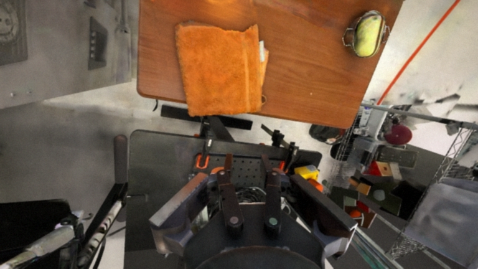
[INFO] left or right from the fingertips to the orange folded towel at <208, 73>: left
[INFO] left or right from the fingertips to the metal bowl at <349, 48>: right
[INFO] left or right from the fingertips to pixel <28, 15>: left
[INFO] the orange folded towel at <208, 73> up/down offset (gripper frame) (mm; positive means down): -90
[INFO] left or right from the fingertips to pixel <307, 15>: right
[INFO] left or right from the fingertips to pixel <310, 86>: right
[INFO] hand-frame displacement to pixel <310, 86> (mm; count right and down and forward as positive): (180, -54, 285)
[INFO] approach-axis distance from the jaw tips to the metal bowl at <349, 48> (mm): 299
